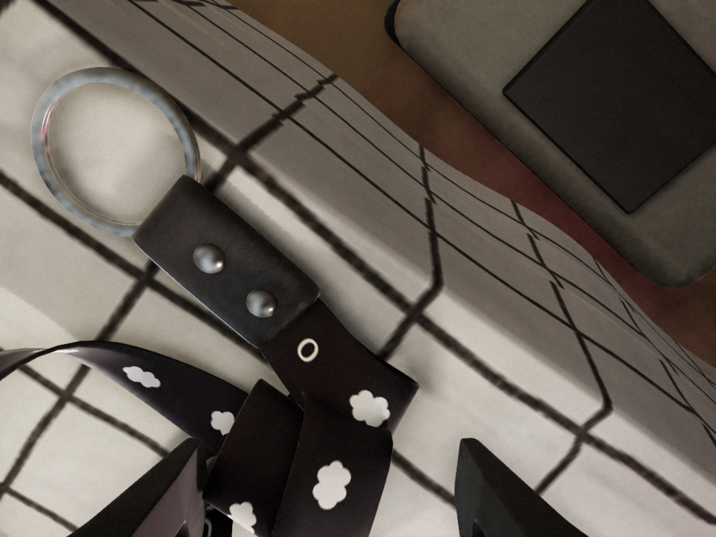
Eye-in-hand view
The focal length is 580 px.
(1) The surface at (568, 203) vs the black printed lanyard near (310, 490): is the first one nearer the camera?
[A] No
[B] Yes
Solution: A
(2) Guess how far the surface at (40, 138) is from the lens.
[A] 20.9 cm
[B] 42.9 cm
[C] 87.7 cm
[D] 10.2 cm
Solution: D
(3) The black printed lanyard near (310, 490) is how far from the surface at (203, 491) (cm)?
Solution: 2.0 cm
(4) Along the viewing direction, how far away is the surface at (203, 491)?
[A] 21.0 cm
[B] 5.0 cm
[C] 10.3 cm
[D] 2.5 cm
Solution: C
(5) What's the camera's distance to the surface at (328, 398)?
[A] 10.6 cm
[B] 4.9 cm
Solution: A
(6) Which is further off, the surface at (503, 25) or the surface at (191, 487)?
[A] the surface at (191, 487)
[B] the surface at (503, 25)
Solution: B
